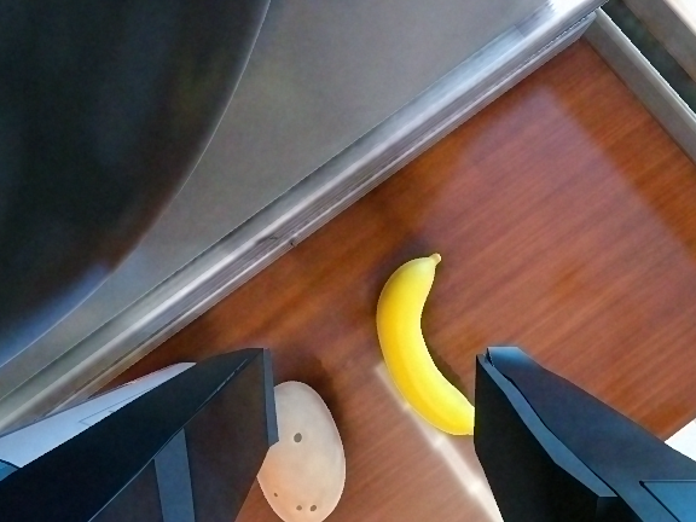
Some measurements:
Which of the spot at pixel x=372, y=279 and the yellow banana at x=407, y=300 is at the front, depth-wise?
[A] the spot at pixel x=372, y=279
[B] the yellow banana at x=407, y=300
B
Which of the spot at pixel x=626, y=307 and the spot at pixel x=166, y=51 is at the front, depth-wise?
[A] the spot at pixel x=166, y=51
[B] the spot at pixel x=626, y=307
A
Find the distance between the spot at pixel x=500, y=121 and the camera.
[A] 7.1 cm
[B] 28.1 cm
[C] 14.2 cm
C
